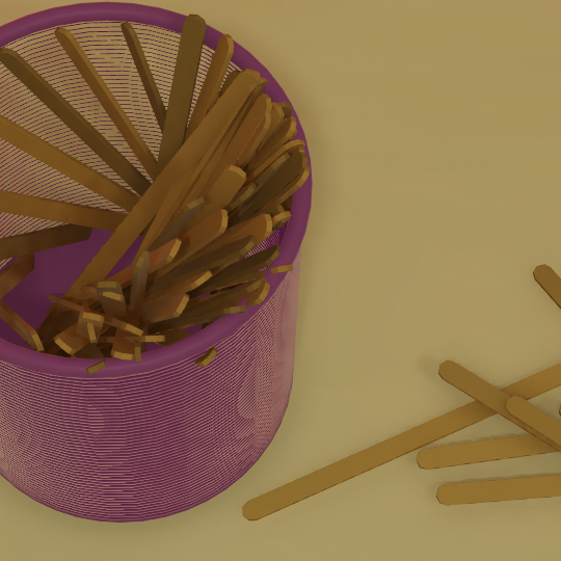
the spot at x=144, y=371 depth (from camera): 53.1cm
the spot at x=169, y=379 depth from viewpoint: 54.3cm
depth to the spot at x=233, y=311: 53.1cm
the loose tan wooden stick at pixel x=317, y=481 observed depth: 61.8cm
viewer distance to the wooden stirrer at pixel x=23, y=70: 56.8cm
camera range to the wooden sticks at pixel x=195, y=243: 54.9cm
the wooden stirrer at pixel x=23, y=70 ↔ the loose tan wooden stick at pixel x=317, y=481 distance: 12.5cm
front-most of the spot at x=292, y=382, the spot at x=118, y=388: The spot at x=118, y=388
